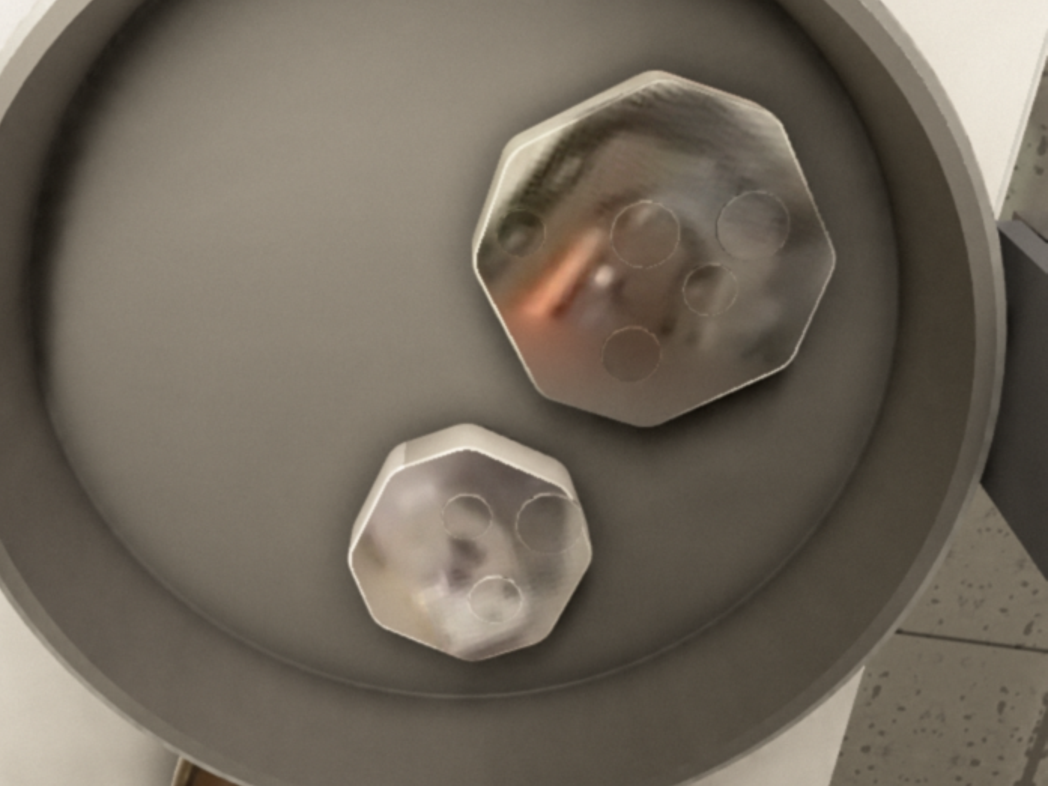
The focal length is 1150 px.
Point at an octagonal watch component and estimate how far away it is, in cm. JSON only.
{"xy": [692, 248], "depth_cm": 7.7}
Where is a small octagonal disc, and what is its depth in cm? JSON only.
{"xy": [447, 574], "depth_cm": 8.4}
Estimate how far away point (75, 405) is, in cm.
8.6
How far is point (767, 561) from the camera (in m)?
0.091
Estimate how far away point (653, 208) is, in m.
0.076
